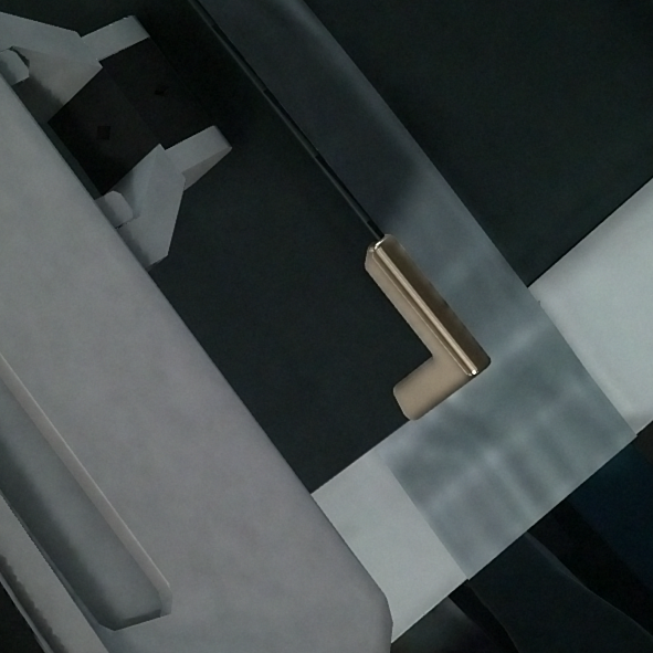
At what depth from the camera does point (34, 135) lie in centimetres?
42.9

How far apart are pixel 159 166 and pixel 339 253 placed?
0.036m

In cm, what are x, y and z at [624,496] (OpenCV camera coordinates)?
(14.4, 8.2, 131.5)

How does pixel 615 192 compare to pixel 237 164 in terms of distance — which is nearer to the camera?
pixel 237 164

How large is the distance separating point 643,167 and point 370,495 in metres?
0.096

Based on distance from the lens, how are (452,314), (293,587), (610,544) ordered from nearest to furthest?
1. (293,587)
2. (452,314)
3. (610,544)

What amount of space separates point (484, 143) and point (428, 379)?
151 millimetres

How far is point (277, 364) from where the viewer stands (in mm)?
509

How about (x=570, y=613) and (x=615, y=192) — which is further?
(x=570, y=613)

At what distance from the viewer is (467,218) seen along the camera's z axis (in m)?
0.608

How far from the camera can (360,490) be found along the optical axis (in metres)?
0.606

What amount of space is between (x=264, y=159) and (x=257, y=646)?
10.2 cm

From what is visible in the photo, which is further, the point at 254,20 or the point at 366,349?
the point at 254,20

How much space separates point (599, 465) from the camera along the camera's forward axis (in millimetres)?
609

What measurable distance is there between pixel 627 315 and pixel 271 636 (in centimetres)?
22.5

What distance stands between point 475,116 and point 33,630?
0.899 ft

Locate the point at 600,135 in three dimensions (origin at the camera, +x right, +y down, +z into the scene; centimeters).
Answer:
(6.1, -4.3, 61.2)

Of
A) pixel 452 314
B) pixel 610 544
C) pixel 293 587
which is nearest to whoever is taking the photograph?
pixel 293 587

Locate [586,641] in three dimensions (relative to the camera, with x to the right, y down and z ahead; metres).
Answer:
(0.100, 0.121, 1.051)

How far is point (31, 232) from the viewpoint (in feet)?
1.368

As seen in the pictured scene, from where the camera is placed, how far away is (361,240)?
0.463 m

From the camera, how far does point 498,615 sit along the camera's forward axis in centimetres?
112.9

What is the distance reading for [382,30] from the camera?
611 mm
